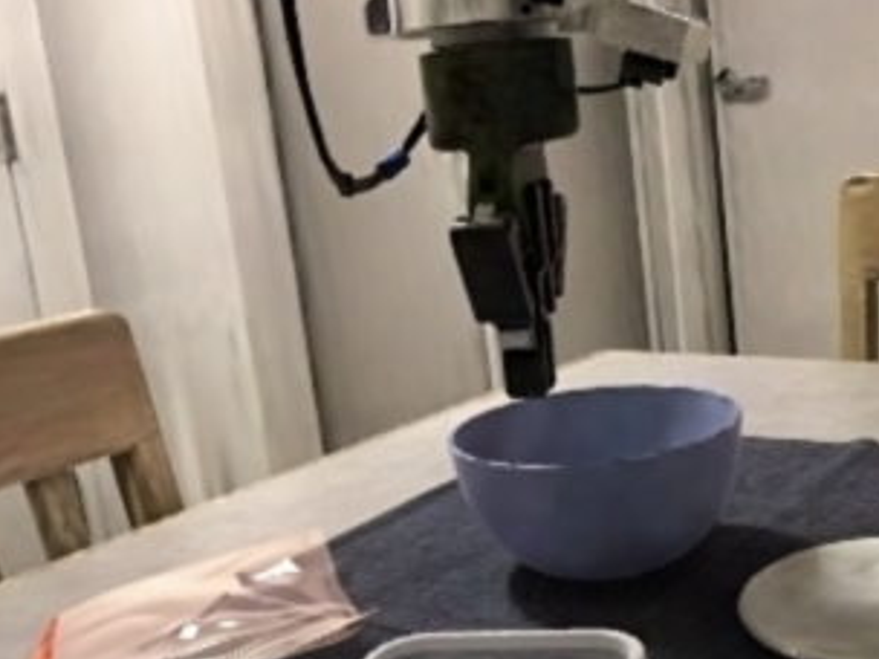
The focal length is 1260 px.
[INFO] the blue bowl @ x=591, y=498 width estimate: 0.132 m.
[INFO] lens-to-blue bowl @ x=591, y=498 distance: 0.574 m.
